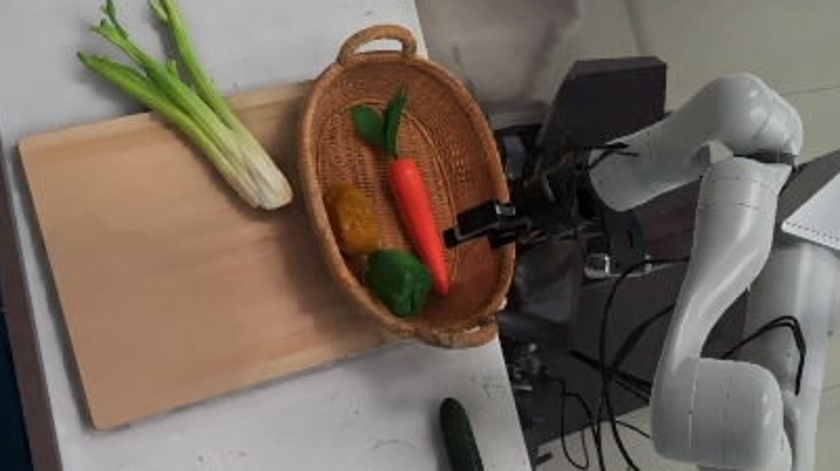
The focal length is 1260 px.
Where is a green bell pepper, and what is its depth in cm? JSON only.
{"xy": [396, 281], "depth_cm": 151.5}
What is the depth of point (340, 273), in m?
1.505
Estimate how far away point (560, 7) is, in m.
2.544
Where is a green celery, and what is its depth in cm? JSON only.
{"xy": [262, 185], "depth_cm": 153.7}
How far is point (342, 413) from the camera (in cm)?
156.7
